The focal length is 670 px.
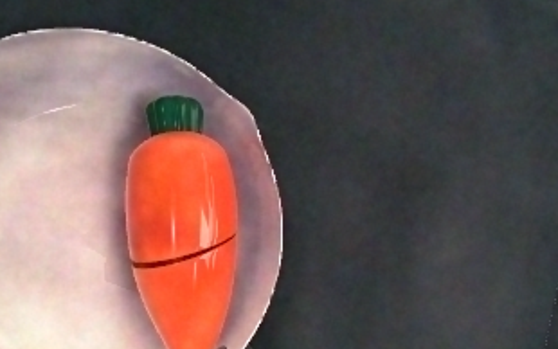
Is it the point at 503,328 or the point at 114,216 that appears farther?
the point at 503,328

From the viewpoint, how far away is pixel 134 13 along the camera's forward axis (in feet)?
0.78

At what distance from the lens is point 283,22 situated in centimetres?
26.2

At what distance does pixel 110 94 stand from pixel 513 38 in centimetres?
18.5

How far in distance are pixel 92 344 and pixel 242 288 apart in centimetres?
5.1

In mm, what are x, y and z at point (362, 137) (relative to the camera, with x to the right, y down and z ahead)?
(33, -14, 265)

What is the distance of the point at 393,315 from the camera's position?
0.25 meters

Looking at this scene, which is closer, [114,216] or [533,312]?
[114,216]

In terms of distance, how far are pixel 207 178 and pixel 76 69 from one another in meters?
0.06

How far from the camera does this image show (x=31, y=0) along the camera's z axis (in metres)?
0.23

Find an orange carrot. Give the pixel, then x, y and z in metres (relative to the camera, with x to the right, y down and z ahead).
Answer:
(173, 162), at (-0.031, -0.003, 0.195)

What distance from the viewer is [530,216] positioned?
28.9 centimetres

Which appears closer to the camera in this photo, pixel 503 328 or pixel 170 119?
pixel 170 119

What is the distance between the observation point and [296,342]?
23.6 centimetres

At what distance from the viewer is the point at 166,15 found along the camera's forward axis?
0.798 ft

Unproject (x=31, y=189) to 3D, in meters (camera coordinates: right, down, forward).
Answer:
(-0.078, 0.005, 0.209)

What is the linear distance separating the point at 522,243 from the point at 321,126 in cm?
10.3

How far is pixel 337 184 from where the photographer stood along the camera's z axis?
0.26m
